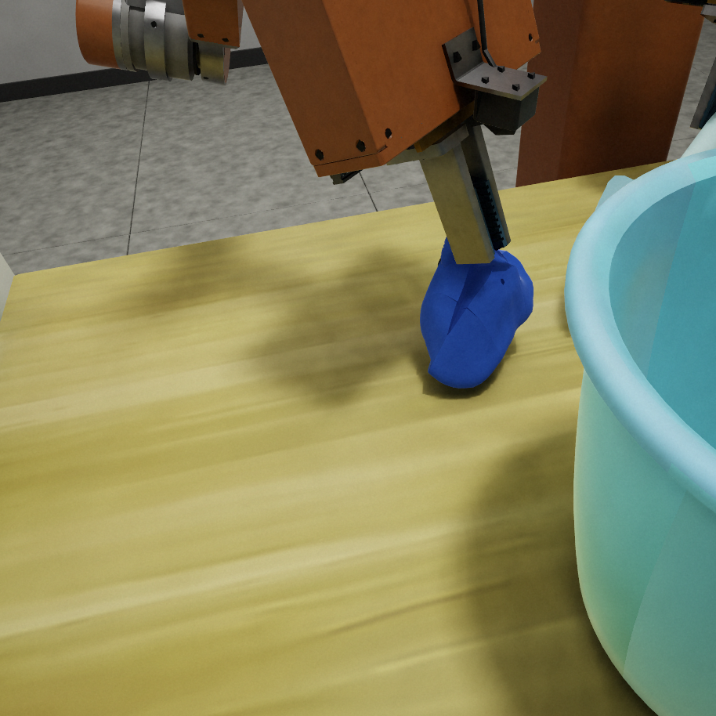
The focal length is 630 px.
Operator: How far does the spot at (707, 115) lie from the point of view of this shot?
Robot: Approx. 44.9 centimeters
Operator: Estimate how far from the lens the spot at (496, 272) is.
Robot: Approx. 36.9 centimeters
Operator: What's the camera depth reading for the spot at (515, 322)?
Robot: Approx. 39.4 centimeters
